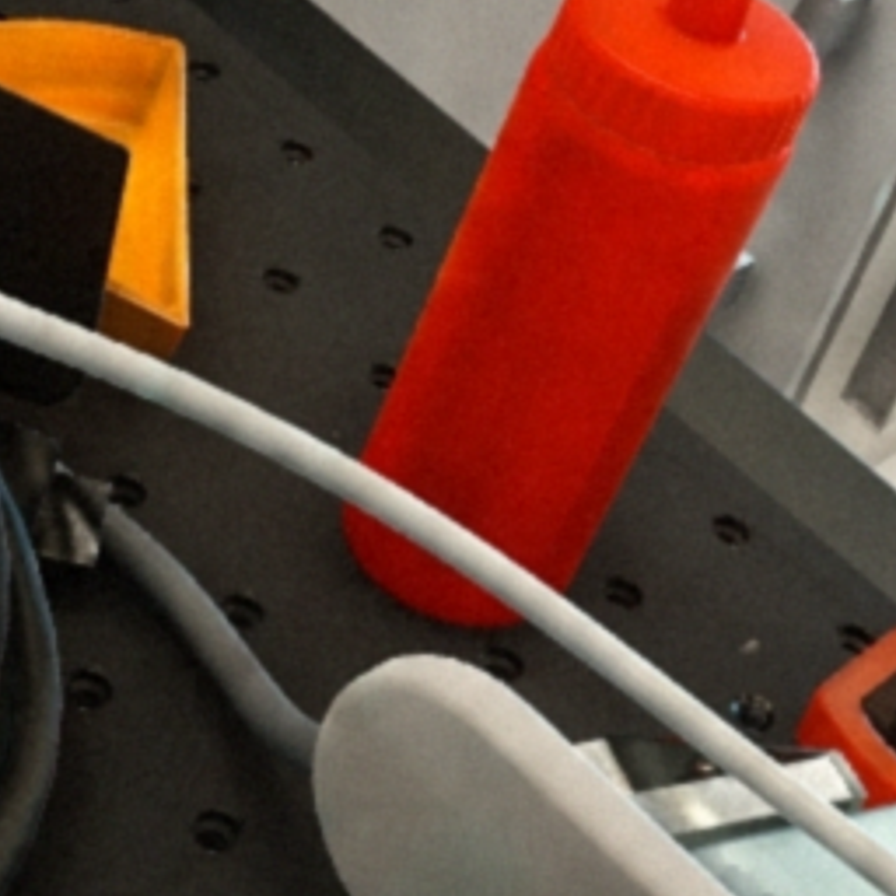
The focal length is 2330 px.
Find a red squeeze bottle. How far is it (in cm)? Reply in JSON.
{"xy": [540, 397], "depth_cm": 29.2}
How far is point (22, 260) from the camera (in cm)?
28.7
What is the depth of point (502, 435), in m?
0.30
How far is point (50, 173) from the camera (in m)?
0.28
